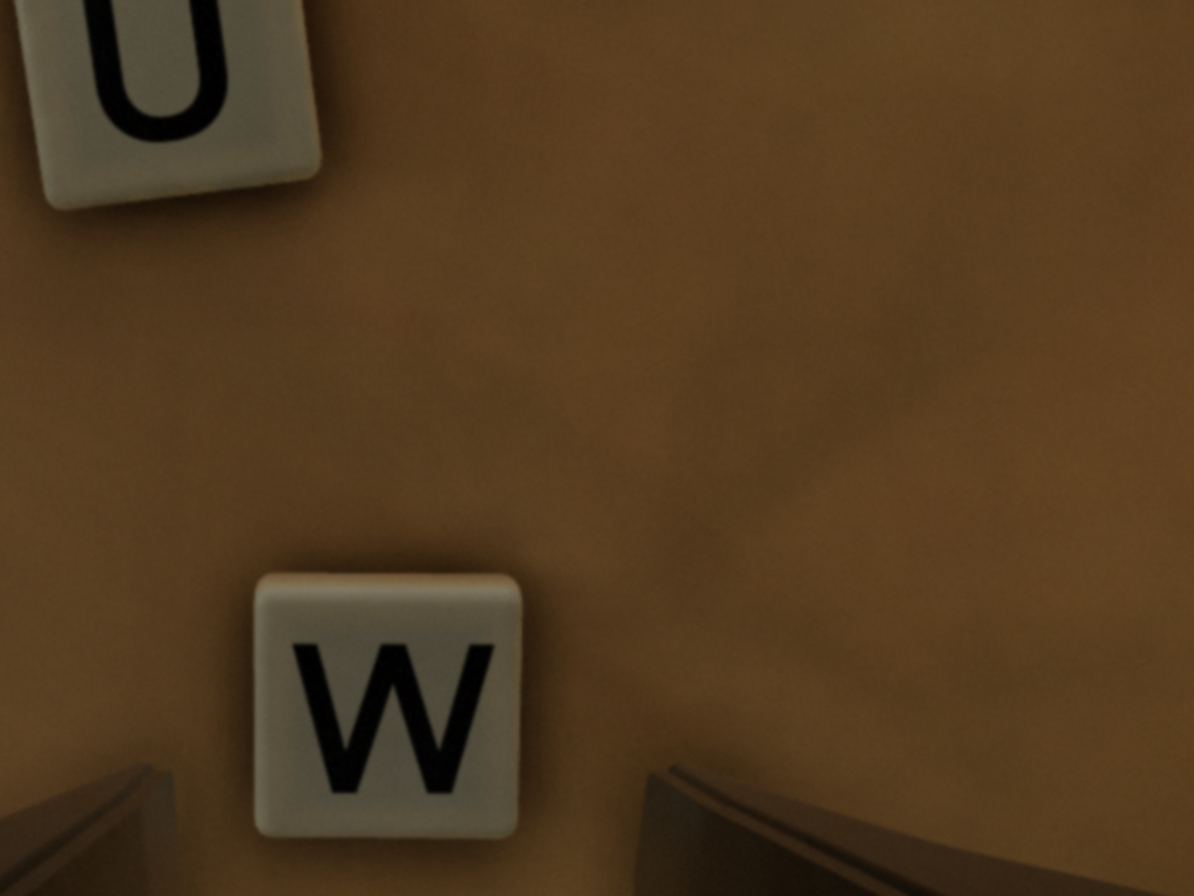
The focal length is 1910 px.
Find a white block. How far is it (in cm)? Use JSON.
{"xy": [437, 655], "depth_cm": 13.3}
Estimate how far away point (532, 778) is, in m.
0.14
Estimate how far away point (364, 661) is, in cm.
13.3
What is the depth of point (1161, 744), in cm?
13.9
